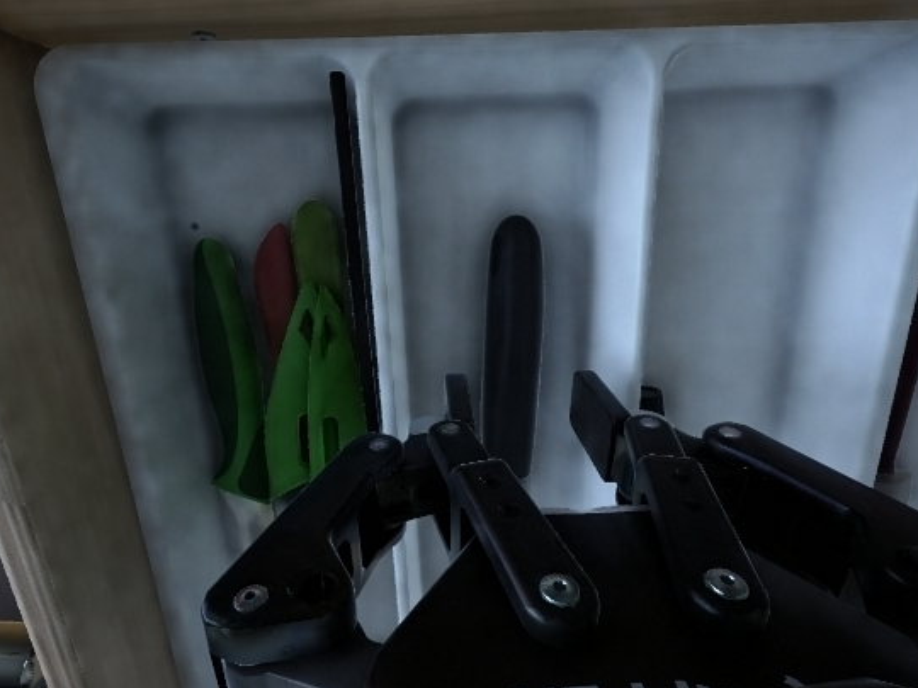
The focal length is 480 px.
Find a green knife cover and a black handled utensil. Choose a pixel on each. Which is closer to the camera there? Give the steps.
Green knife cover: at (291, 405), depth ≈ 20.8 cm
Black handled utensil: at (515, 320), depth ≈ 18.6 cm
Depths: 18.6 < 20.8
Closer to the camera: black handled utensil
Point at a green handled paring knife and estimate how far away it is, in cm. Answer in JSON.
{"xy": [325, 265], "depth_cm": 19.5}
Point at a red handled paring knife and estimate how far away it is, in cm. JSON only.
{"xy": [279, 306], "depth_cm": 19.8}
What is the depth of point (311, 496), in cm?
9.9
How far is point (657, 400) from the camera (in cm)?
20.6
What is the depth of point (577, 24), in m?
0.159
